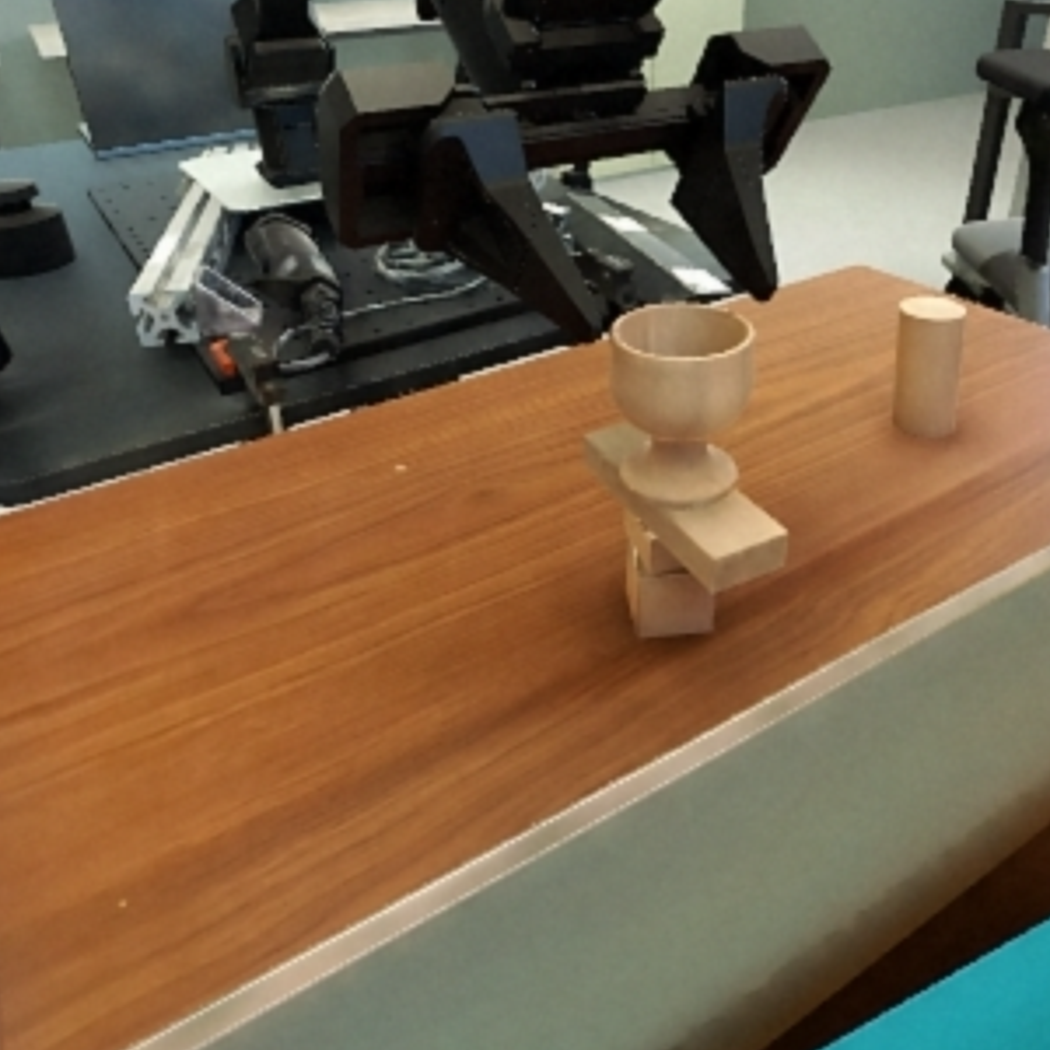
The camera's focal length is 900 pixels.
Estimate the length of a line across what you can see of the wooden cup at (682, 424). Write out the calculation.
Real span: about 7.1 cm
Endpoints: (682, 305), (682, 510)
Span in the image = 510 - 305 = 205 px
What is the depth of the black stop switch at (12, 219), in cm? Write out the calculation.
Real span: about 8.3 cm
Endpoints: (0, 182), (31, 275)
Span in the image = sqrt((31 - 0)^2 + (275 - 182)^2) = 98 px
Distance = focal length * real span / span in the image = 900 * 8.3 / 98 = 76.2 cm
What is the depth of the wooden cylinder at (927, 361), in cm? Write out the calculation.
Real span: about 7.0 cm
Endpoints: (922, 437), (933, 297)
Span in the image = sqrt((933 - 922)^2 + (437 - 297)^2) = 140 px
Distance = focal length * real span / span in the image = 900 * 7.0 / 140 = 45.0 cm
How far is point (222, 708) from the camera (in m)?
0.312
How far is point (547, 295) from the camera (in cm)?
28.8
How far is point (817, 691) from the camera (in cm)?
10.1
